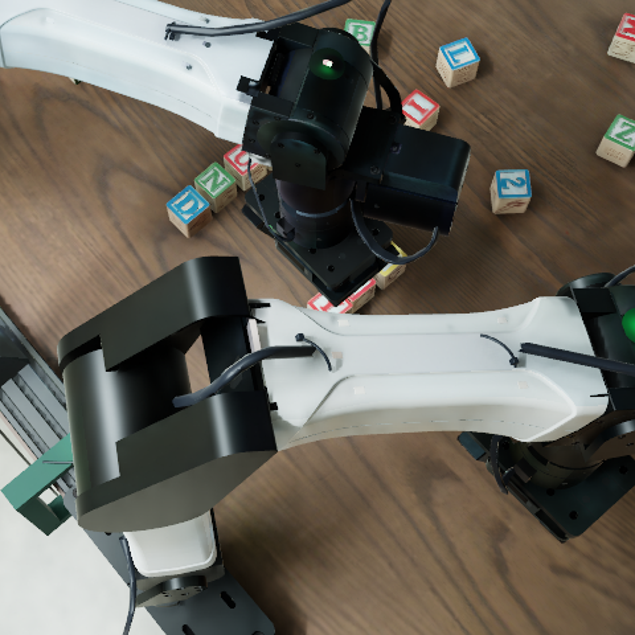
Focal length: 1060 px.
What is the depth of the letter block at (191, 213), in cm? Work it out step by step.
Physical size ≈ 4.0 cm
Endpoints: (174, 196), (204, 226)
Apparent size = sqrt((204 - 174)^2 + (226 - 196)^2) = 42 px
Depth = focal length * physical size / apparent size = 1060 * 4.0 / 42 = 101.0 cm
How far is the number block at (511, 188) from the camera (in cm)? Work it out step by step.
Physical size ≈ 4.0 cm
Endpoints: (511, 169), (511, 212)
Apparent size = 212 - 169 = 43 px
Depth = focal length * physical size / apparent size = 1060 * 4.0 / 43 = 98.6 cm
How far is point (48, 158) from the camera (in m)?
1.066
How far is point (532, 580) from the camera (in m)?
0.863
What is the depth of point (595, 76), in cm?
103.1
